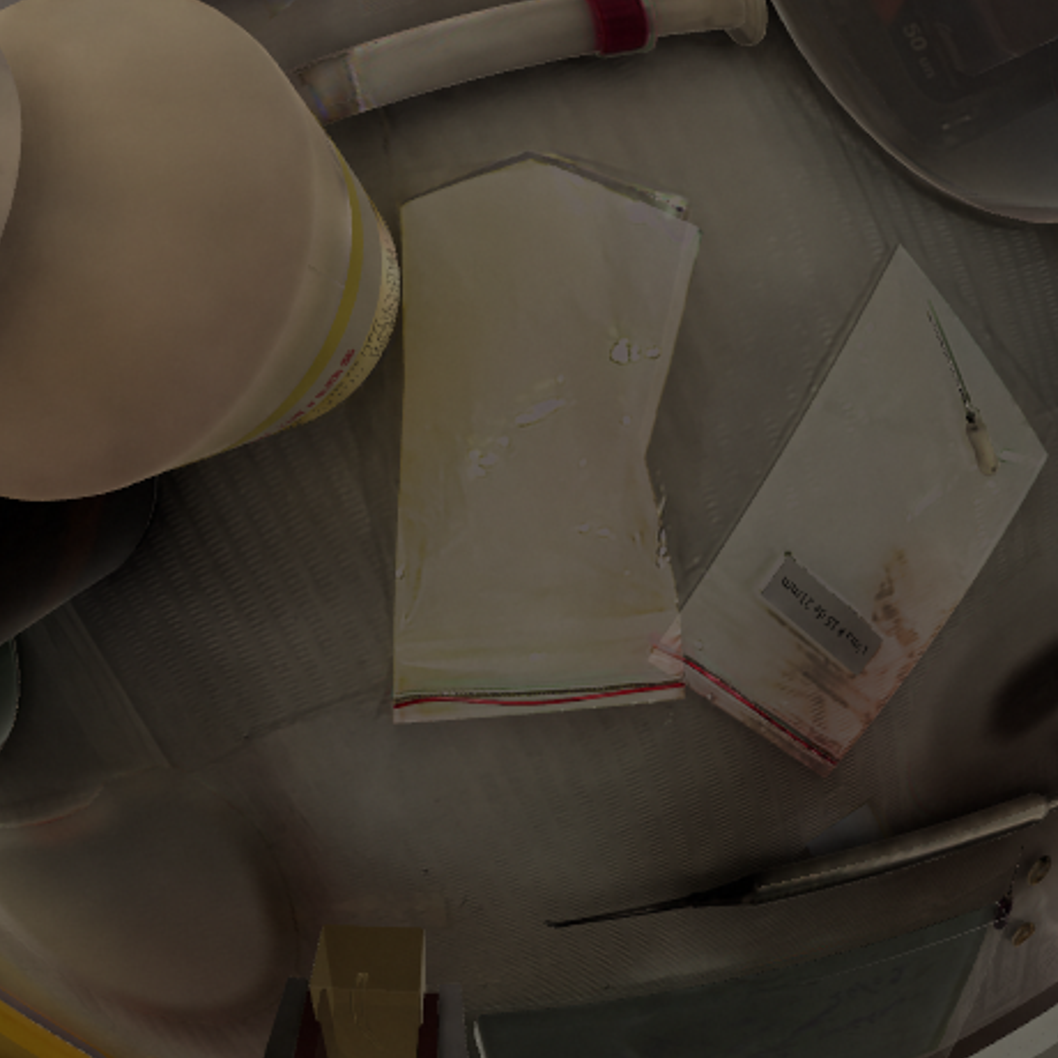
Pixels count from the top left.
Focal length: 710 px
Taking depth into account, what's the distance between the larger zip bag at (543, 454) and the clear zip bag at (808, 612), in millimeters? About 57 mm apart.
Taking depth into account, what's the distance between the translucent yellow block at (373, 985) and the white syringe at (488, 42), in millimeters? About 138 mm apart.
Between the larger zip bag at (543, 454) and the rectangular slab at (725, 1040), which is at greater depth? The rectangular slab is deeper.
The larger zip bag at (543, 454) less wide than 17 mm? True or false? False
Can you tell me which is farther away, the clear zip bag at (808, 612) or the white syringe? The clear zip bag is further.
